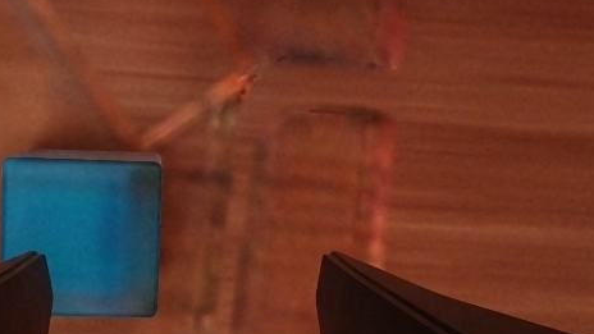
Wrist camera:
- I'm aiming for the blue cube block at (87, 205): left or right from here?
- left
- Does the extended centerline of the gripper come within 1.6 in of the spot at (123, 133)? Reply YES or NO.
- YES
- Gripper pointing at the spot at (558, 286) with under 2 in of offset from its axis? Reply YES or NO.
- NO
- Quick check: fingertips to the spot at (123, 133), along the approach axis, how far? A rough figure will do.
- 2 in
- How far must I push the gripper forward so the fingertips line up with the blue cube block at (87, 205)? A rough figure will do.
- 1 in
